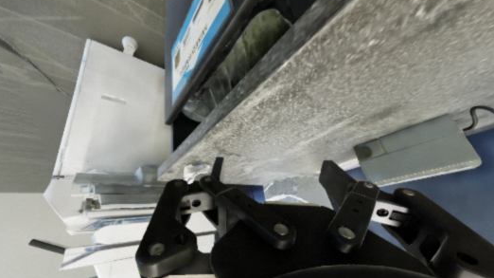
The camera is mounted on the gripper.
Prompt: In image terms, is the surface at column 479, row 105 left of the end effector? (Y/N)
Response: N

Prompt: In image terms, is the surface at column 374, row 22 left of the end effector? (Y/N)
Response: N

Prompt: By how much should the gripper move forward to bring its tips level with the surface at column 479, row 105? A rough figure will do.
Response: 20 centimeters

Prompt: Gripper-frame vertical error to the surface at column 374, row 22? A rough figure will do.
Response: up: 12 centimeters

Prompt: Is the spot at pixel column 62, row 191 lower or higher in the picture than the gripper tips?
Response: lower

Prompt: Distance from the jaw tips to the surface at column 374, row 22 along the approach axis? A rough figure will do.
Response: 4 centimeters

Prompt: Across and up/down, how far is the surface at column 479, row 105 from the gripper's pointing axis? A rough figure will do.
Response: right: 39 centimeters and up: 3 centimeters

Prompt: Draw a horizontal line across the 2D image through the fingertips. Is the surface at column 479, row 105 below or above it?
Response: above

